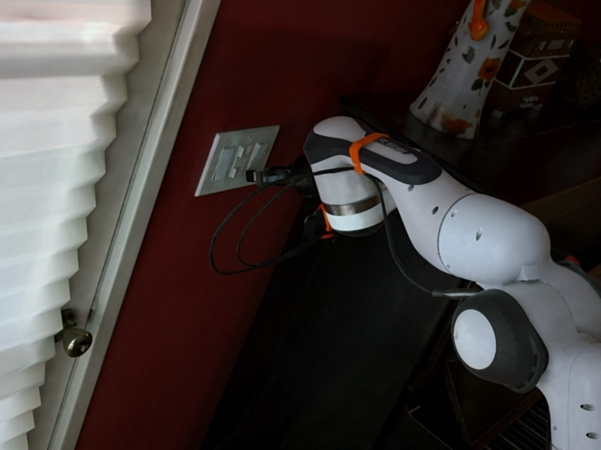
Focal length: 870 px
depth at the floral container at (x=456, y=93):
1.6 m
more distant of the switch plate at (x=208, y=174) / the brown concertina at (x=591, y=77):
the brown concertina
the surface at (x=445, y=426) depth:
1.7 m
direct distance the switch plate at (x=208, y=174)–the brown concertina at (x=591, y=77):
1.2 m
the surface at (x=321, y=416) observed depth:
1.8 m
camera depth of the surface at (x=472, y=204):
1.1 m
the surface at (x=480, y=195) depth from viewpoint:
1.1 m
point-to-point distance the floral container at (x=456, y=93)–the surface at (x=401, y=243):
0.3 m
